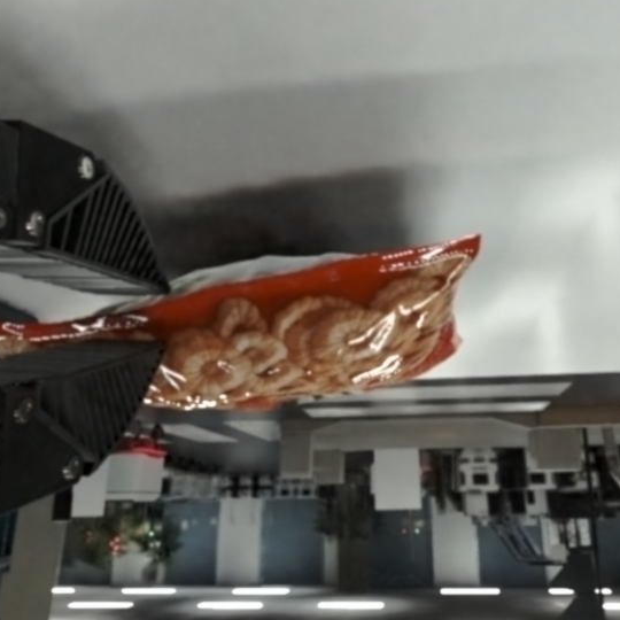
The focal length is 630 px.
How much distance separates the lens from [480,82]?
158 millimetres

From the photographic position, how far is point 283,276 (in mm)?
181

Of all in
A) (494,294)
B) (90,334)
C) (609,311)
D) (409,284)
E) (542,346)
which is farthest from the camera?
(542,346)

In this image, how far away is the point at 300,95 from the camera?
16.6 cm

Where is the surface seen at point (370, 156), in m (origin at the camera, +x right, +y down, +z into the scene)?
(0.019, -0.048, 0.195)

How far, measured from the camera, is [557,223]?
0.239 metres

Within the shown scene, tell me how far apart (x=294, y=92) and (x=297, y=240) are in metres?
0.099

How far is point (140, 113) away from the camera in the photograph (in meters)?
0.176

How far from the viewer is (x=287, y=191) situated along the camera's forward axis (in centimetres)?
21.8

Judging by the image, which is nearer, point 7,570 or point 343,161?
point 343,161

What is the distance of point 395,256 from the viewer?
0.175 metres

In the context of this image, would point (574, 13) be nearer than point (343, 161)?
Yes

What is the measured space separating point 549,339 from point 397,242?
20.3 centimetres

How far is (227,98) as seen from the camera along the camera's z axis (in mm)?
168

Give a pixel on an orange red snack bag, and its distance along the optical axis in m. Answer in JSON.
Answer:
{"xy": [335, 317], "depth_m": 0.195}

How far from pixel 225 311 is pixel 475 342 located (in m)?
0.264

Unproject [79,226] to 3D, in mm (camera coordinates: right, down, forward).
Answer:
(-52, -19, 146)

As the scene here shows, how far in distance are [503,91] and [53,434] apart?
137mm
